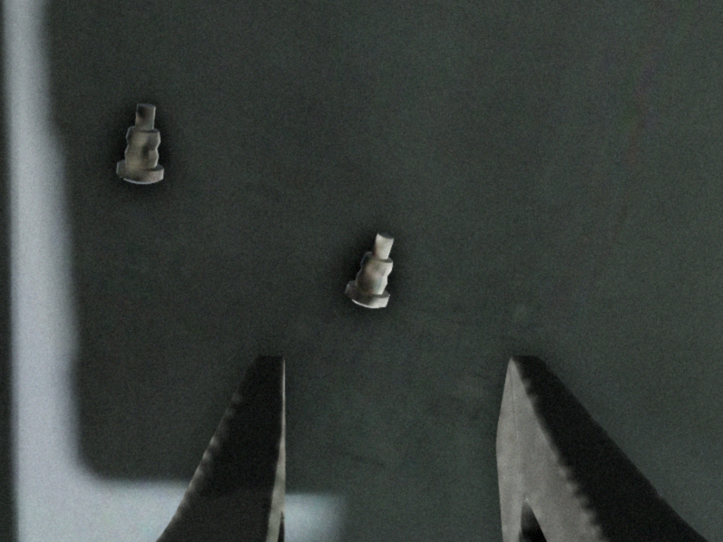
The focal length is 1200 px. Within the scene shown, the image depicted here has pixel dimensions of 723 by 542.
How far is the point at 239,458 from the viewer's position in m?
0.10

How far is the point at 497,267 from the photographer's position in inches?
5.68

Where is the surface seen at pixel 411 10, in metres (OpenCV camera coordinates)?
(0.005, -0.028, 0.129)

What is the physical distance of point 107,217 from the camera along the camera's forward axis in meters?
0.14

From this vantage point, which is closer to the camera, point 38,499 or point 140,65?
point 140,65

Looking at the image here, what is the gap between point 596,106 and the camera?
135 mm

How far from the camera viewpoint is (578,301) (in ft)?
0.48

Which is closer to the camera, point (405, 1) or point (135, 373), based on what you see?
point (405, 1)

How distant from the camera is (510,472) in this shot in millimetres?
124

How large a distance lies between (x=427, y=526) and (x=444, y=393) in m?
0.02

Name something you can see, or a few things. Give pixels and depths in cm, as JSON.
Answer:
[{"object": "small grey stepped cylinder", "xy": [366, 278], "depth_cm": 14.0}]

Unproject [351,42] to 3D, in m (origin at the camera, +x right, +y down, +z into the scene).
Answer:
(-0.001, -0.025, 0.130)

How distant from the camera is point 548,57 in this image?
0.434ft

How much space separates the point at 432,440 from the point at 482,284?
2.4 centimetres

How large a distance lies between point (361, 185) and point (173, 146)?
0.072 ft

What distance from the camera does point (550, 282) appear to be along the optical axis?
0.477 feet

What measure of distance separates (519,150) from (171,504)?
0.07 meters

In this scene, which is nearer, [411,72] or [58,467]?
[411,72]
